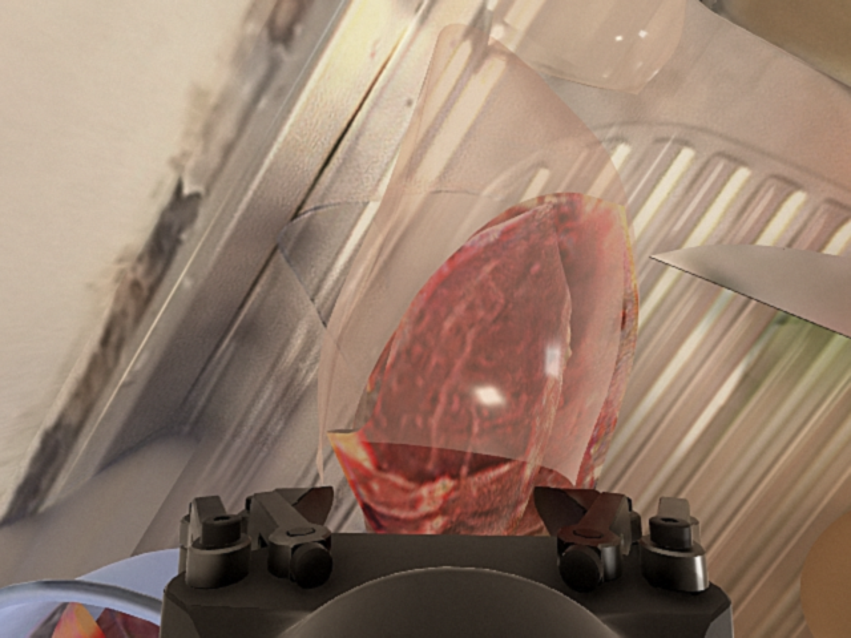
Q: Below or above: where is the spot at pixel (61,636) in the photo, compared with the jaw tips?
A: below
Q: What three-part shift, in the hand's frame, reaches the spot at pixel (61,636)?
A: 174 millimeters left / 72 millimeters down / 32 millimeters forward
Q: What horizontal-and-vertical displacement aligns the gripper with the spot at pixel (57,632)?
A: 178 millimeters left / 71 millimeters down
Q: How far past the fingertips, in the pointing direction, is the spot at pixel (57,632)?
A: 34 millimeters
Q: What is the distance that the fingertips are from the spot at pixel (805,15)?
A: 312 millimeters
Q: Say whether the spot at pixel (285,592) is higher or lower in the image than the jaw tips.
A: lower
